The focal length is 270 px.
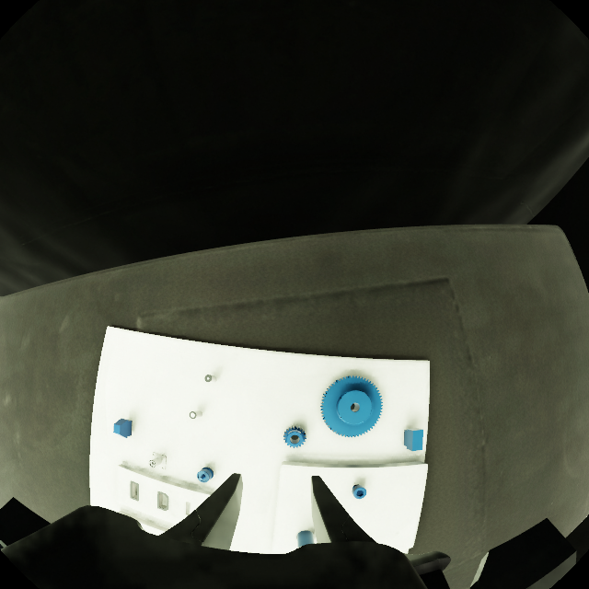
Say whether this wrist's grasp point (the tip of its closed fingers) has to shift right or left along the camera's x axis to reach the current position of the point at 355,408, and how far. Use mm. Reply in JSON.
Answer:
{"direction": "right", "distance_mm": 69}

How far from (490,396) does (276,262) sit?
313mm

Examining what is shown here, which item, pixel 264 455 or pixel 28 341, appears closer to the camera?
pixel 264 455

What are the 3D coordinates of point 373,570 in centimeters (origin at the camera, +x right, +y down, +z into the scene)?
(0.7, 2.6, 1.5)

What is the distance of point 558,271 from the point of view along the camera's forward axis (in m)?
0.32

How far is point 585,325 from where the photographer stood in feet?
0.91

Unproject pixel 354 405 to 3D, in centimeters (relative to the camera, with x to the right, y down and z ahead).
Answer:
(6.1, 11.2, 25.0)

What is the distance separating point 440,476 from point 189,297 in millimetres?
358

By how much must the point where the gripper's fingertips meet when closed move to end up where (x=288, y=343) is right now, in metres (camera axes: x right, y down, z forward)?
(0.003, -0.042, 0.169)

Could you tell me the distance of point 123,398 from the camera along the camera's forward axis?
24.7cm

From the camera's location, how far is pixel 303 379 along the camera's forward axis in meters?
0.26

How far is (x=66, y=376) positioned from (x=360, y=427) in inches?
14.58

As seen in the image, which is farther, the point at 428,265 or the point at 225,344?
the point at 428,265

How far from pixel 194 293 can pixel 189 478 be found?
0.686 feet

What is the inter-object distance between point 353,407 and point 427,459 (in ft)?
0.36

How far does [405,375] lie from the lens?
260 mm

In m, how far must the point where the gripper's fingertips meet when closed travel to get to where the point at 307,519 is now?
0.15

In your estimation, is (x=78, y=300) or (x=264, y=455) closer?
(x=264, y=455)

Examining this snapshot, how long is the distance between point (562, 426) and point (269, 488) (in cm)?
43.2

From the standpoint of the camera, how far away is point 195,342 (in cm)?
27.3

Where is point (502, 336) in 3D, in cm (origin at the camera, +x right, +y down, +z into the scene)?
(27.6, 5.6, 27.8)

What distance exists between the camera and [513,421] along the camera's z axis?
9.34 inches

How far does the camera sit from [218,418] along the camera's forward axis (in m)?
0.24

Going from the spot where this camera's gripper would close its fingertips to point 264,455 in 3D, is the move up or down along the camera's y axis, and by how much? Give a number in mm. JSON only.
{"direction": "down", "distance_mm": 65}

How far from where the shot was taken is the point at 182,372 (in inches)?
10.27
